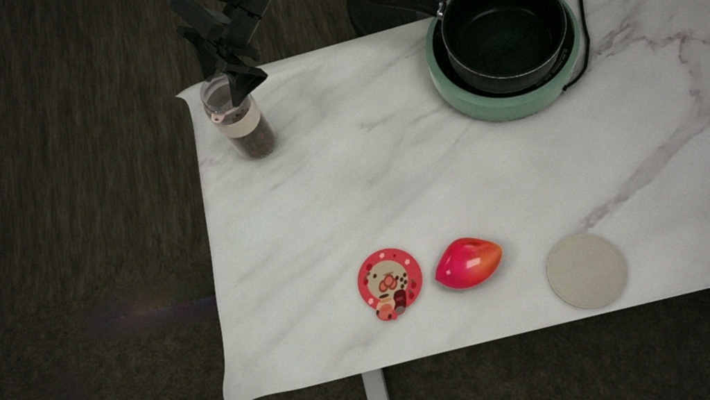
Prompt: Can you estimate how far the clear bottle at pixel <257, 130> is from the black power cord at pixel <584, 26>?
Response: around 2.1 feet

Prompt: What's the camera's distance to the black power cord at pixel <584, 26>?
Response: around 4.1 feet

Prompt: Can you tell if the spot at pixel <71, 153> is closer to the camera than the red round coaster at pixel <382, 270>?
Response: no

Prompt: how far apart the red round coaster at pixel <382, 270> and the spot at pixel <299, 76>
Response: around 1.4 feet

